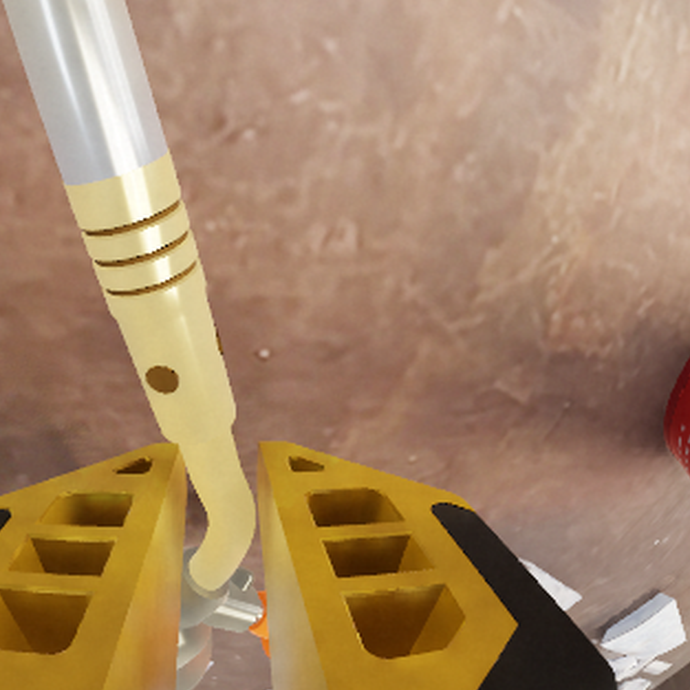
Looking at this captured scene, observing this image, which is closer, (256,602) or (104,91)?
(104,91)

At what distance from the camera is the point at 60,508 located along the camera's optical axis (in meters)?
0.066

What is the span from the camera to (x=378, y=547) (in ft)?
0.211

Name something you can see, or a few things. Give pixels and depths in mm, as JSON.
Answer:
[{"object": "white paper", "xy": [662, 633], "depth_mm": 239}]

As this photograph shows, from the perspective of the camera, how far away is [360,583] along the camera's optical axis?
5.4 centimetres

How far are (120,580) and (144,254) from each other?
34 millimetres

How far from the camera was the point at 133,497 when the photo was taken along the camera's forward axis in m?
0.069

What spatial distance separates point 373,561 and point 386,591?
13 mm

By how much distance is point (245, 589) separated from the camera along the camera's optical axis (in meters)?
0.103

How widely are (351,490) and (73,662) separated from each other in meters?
0.045

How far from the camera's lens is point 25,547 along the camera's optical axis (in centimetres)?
5.4

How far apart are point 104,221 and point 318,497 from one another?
4.6cm

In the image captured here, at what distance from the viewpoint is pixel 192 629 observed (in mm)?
93

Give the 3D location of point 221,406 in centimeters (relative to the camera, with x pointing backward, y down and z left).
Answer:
(-6.9, 0.8, 1.5)

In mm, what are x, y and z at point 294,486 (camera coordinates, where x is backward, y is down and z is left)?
(-75, 19, 7)

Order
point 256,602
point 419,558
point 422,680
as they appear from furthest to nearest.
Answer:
point 256,602 → point 419,558 → point 422,680

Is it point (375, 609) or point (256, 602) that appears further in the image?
point (256, 602)

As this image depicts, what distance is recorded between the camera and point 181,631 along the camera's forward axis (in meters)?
0.091
